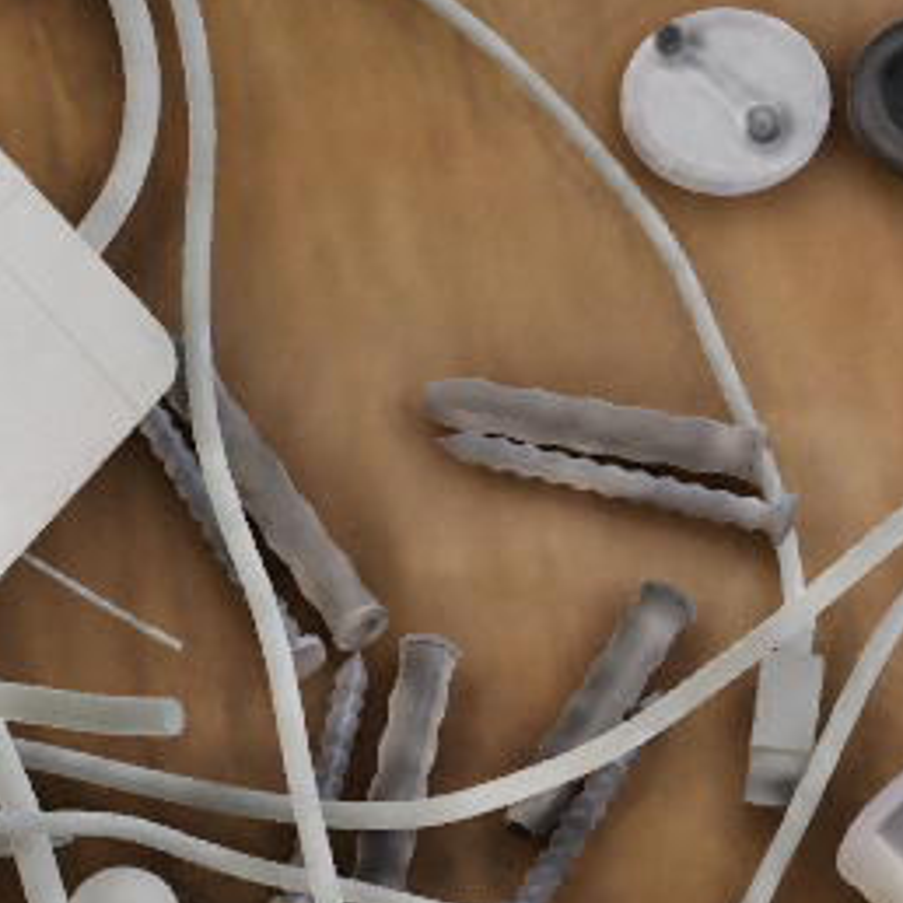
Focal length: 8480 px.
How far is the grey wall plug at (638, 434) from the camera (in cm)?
106.0
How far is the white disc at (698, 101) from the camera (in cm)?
109.6
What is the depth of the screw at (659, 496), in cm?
108.2
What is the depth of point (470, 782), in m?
1.036
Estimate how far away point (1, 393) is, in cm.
102.3
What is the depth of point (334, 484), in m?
1.058
